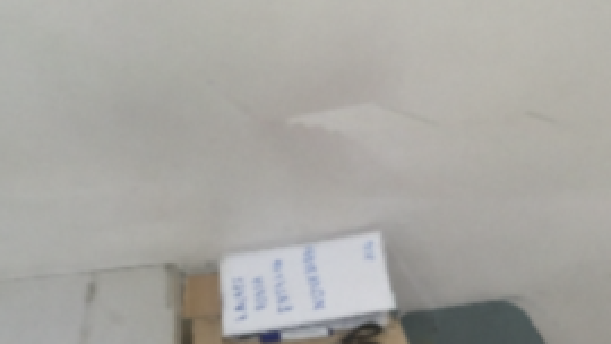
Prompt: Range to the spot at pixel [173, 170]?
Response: The camera depth at the spot at pixel [173, 170] is 1.34m.

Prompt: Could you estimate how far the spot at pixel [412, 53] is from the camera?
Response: The range from the camera to the spot at pixel [412, 53] is 1.29m.

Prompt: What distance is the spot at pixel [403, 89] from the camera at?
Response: Seen from the camera, the spot at pixel [403, 89] lies at a depth of 1.33m.

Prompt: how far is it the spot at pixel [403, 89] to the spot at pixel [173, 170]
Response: The estimated distance from the spot at pixel [173, 170] to the spot at pixel [403, 89] is 0.48m.

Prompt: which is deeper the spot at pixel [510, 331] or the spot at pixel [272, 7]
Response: In terms of distance to the camera, between the spot at pixel [510, 331] and the spot at pixel [272, 7] the larger belongs to the spot at pixel [510, 331].

